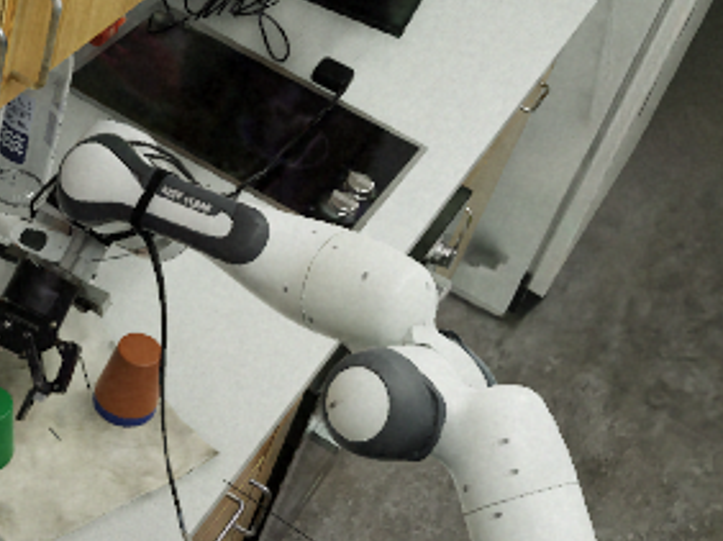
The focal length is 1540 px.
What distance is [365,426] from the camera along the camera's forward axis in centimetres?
140.5

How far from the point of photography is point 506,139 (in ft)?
9.609

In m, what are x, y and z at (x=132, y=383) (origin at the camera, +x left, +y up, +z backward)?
(0.267, -0.131, -1.788)

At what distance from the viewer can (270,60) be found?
246.6 centimetres

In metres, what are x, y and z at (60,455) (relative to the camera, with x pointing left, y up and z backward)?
(0.348, -0.213, -1.773)

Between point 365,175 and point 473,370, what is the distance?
2.682 feet

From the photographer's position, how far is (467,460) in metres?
1.409

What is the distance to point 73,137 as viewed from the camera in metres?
2.186

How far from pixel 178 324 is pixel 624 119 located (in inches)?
57.13

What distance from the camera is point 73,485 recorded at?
1744 millimetres

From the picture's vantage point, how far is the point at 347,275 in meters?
1.492

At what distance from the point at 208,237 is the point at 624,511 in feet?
6.240

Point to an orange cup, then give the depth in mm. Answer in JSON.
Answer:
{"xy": [134, 398], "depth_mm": 1802}

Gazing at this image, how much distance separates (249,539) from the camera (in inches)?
94.16
